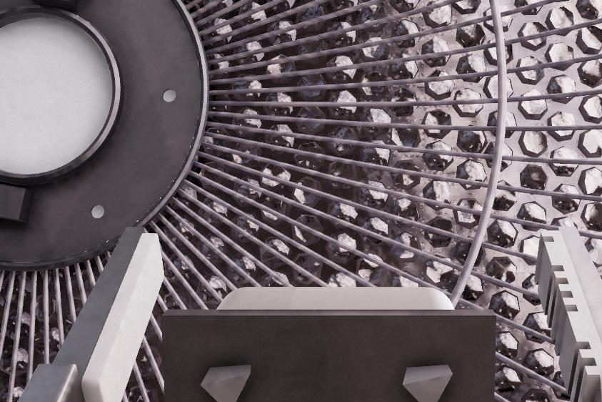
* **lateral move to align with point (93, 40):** Left 8.6 cm.
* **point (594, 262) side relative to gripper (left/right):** Right.
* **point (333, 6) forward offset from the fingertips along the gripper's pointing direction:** 13.6 cm.
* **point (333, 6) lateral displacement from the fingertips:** Left 0.8 cm.
